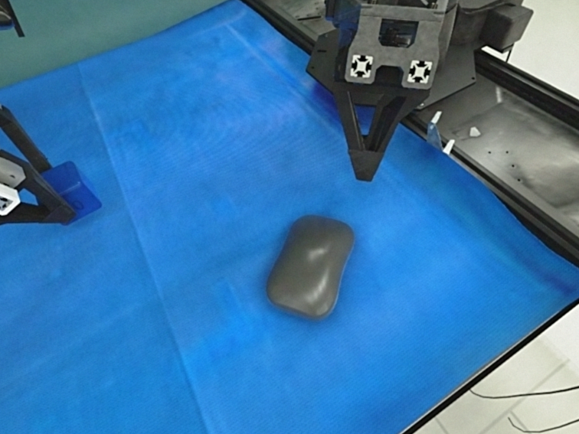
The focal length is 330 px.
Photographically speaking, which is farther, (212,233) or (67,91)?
(67,91)

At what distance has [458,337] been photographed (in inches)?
10.54

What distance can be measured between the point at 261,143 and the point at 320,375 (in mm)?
277

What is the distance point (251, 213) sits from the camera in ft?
1.168

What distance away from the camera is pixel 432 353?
263 mm

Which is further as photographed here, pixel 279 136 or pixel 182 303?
pixel 279 136

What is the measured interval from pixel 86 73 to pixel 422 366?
0.641 m

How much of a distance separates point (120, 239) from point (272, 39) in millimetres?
410

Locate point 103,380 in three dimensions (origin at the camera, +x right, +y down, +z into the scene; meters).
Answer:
(-0.156, 0.136, 0.272)

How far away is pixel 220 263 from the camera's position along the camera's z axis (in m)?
0.325

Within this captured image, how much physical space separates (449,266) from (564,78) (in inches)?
21.04

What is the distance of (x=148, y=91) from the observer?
50.4 centimetres

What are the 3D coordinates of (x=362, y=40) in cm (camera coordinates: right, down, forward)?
(3.7, -9.0, 16.7)

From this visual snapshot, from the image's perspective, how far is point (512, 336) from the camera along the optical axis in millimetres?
265

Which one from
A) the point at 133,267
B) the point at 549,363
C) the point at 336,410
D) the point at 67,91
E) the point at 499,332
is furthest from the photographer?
the point at 549,363

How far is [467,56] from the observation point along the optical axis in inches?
16.15

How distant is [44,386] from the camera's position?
27.3cm

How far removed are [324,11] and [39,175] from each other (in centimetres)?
55.7

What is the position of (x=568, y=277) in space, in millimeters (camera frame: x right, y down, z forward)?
(237, 51, 277)

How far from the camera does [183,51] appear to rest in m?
0.563

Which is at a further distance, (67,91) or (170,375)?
(67,91)

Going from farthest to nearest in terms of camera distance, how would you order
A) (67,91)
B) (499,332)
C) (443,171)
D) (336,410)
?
1. (67,91)
2. (443,171)
3. (499,332)
4. (336,410)

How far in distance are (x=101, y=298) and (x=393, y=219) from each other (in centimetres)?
29.9
